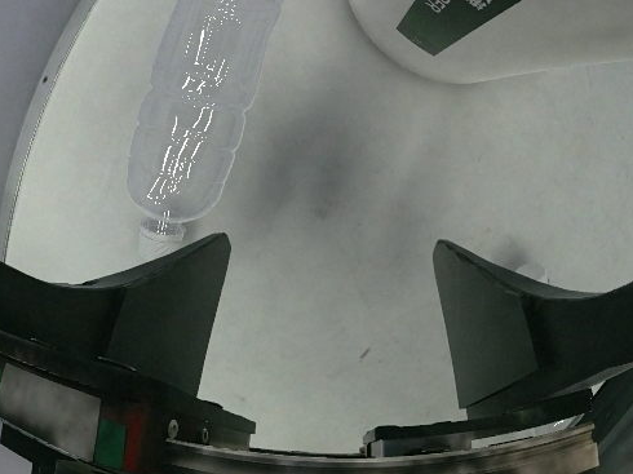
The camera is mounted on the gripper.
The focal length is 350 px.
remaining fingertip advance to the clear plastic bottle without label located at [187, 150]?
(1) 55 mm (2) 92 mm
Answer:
1
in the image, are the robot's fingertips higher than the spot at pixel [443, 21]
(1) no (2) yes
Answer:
1
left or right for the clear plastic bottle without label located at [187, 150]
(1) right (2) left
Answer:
2
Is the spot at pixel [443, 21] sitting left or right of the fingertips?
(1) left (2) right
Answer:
2
